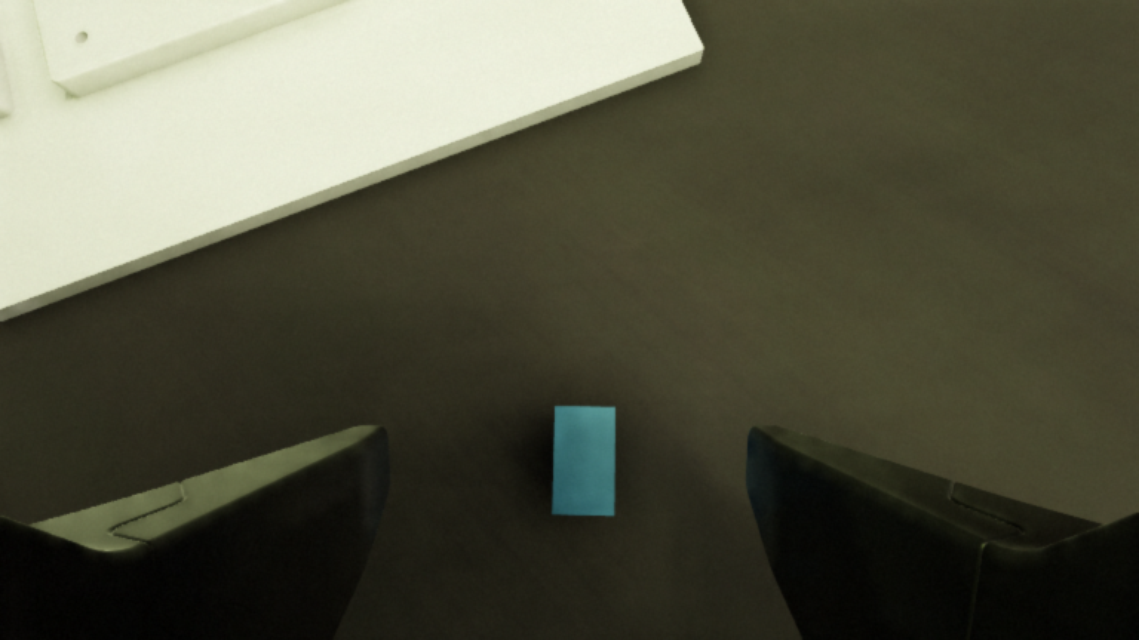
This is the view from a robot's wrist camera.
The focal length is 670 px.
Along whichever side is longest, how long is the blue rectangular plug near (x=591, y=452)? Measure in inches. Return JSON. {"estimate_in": 0.8}
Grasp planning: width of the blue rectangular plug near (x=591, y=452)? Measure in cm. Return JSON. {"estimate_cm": 1.2}
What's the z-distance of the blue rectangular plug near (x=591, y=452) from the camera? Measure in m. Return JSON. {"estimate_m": 0.131}
